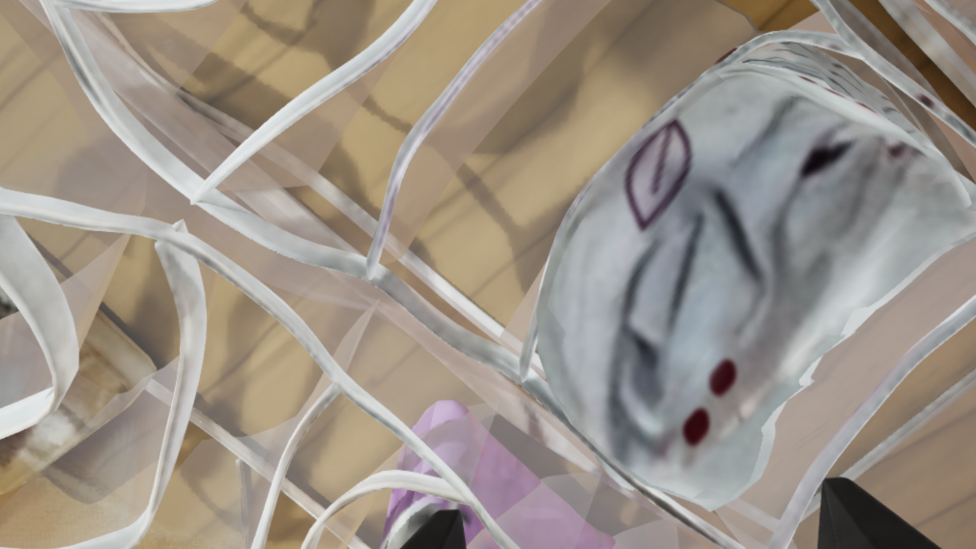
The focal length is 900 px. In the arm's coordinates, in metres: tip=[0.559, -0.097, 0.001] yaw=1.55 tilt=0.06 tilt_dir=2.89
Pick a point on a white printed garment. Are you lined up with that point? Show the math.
White printed garment: at (691, 350)
Where the gripper would land: (629, 393)
Error right in the image ≈ 0.010 m
Error up in the image ≈ 0.007 m
Image right, in the arm's axes = (cos(yaw), sin(yaw)) = (cos(1.55), sin(1.55)) = (0.021, 1.000)
Image up, in the arm's axes = (-sin(yaw), cos(yaw)) = (-1.000, 0.021)
Move = error right · image right + error up · image up = 0.010 · (0.021, 1.000) + 0.007 · (-1.000, 0.021) = (-0.007, 0.010) m
Goal = tip + move = (0.559, -0.097) + (-0.007, 0.010) = (0.552, -0.087) m
Distance to move = √((-0.007)² + 0.010²) = 0.012 m
Lined up (within 0.02 m)? 0.012 < 0.02, so yes
